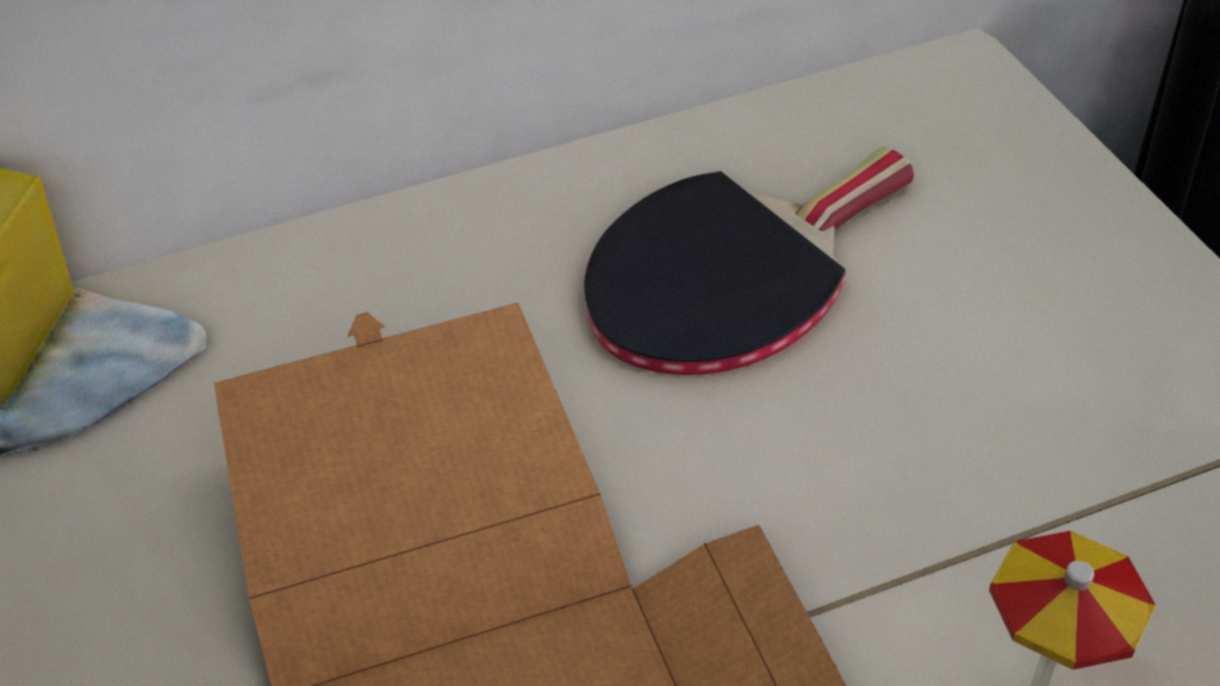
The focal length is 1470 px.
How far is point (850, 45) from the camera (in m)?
1.09
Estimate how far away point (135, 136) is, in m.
0.90
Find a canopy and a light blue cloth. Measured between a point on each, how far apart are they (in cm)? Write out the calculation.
Canopy: pixel (1075, 624), depth ≈ 60.5 cm
Light blue cloth: pixel (69, 370), depth ≈ 88.0 cm
Difference across the image ≈ 52.6 cm
Depth difference = 88.0 - 60.5 = 27.5 cm
Straight-line distance = √(difference across the image² + depth difference²) = √(52.6² + 27.5²) = 59.4 cm
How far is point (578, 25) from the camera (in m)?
0.98
